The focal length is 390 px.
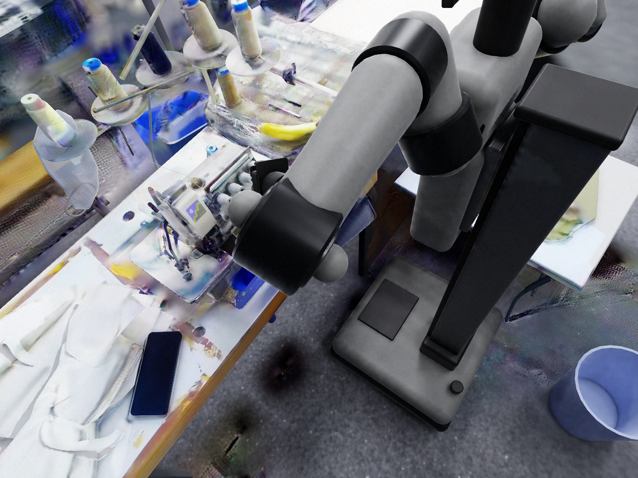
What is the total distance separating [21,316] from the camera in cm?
79.4

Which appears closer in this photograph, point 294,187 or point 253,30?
point 294,187

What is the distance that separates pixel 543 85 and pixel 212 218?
60.5 cm

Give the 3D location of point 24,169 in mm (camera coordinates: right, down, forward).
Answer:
(-1251, -298, 1644)

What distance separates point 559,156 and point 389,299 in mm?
1003

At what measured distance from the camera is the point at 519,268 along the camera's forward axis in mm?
743

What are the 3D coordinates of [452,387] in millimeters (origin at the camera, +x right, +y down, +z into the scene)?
(433, 482, 1257)

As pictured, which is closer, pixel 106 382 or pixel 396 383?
pixel 106 382

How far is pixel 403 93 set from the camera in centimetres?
35.7

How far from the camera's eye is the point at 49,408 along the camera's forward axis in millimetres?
708

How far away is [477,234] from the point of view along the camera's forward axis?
75.8 cm

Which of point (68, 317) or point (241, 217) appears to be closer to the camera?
point (241, 217)

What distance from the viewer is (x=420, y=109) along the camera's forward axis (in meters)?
0.400

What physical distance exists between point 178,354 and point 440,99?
71.8 cm

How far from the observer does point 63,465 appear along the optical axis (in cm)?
68.0

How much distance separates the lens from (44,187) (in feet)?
5.360

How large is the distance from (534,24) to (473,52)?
0.110m
